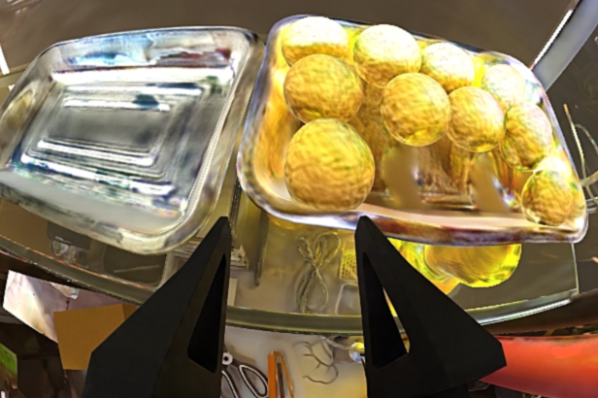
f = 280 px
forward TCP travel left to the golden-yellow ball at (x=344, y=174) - 3.2 centimeters
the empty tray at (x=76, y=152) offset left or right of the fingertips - Left by 19.5 centimeters
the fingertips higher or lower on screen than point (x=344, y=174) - Lower
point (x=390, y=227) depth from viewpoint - 13.9 centimeters
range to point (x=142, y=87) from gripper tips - 21.4 centimeters
